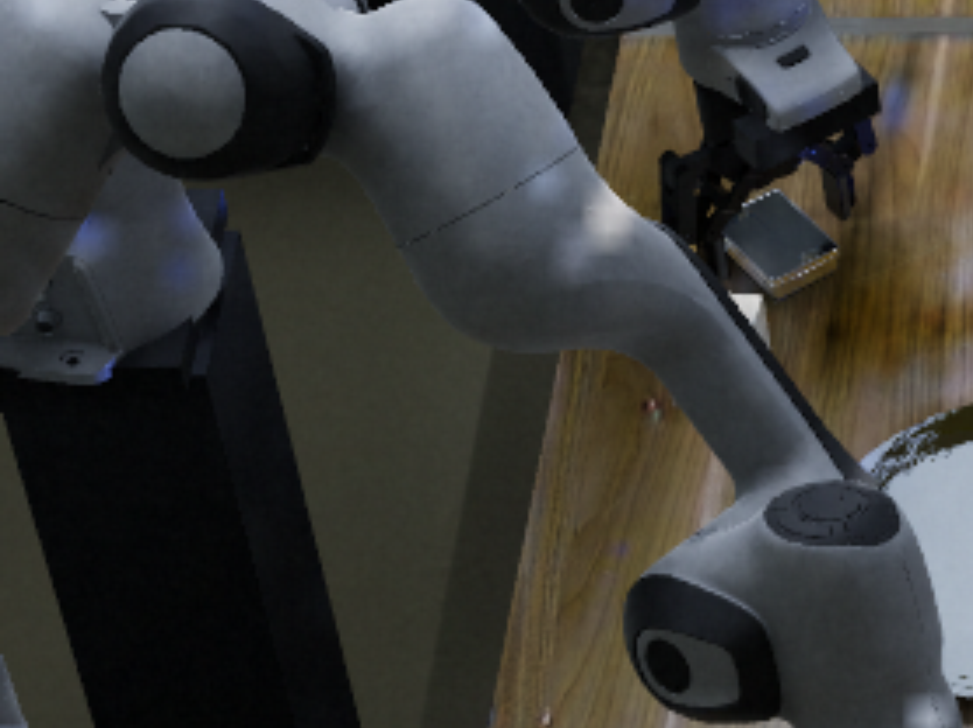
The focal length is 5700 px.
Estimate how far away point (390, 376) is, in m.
4.921
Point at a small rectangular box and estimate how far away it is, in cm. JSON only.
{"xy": [768, 222], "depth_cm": 365.5}
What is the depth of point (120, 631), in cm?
382.2
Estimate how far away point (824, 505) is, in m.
2.957
